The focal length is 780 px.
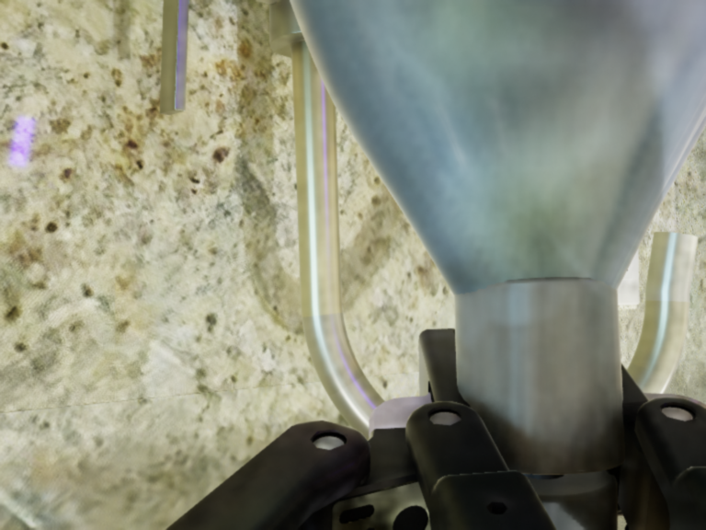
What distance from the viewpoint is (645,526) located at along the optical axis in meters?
0.124

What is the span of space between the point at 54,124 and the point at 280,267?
155 mm

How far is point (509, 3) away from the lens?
119 millimetres

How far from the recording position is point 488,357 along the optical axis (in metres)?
0.127

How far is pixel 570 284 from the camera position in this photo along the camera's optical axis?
4.89 inches

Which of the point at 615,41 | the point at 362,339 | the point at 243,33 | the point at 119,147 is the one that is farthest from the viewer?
the point at 362,339

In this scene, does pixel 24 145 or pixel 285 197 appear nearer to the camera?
pixel 24 145

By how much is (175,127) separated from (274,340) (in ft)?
0.455

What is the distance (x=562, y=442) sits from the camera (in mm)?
122

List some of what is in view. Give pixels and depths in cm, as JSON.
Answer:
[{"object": "tap spout", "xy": [314, 316], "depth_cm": 42.2}]

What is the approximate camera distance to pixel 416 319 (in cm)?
55.7

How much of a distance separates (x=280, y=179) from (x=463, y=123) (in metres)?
0.366

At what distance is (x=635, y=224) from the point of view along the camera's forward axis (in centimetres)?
12.9

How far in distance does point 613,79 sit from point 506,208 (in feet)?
0.084

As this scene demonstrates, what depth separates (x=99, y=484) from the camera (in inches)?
15.68

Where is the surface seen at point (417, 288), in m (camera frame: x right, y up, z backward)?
(0.046, -0.017, -0.559)

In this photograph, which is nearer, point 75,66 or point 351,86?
point 351,86

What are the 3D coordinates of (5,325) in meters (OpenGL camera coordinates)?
(-0.166, -0.029, -0.372)
